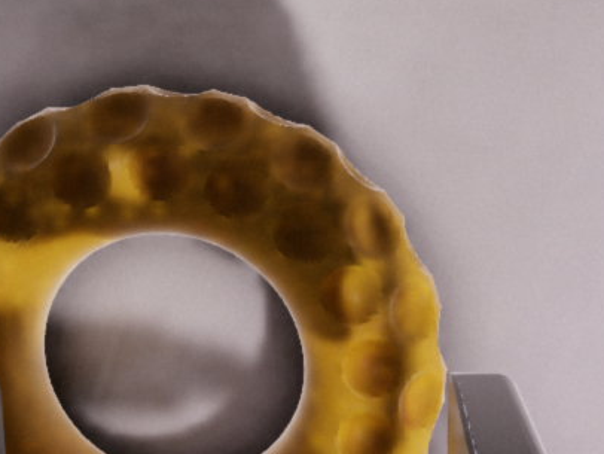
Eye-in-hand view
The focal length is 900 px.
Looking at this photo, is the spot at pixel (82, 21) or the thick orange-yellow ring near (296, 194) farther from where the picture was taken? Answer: the spot at pixel (82, 21)
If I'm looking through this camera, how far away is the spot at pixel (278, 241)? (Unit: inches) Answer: 5.2 in
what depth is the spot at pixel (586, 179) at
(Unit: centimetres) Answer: 14.7 cm
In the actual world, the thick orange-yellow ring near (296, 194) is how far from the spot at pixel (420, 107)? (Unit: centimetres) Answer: 3.1 cm
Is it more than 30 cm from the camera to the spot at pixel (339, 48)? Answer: no
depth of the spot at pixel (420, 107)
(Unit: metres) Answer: 0.148 m
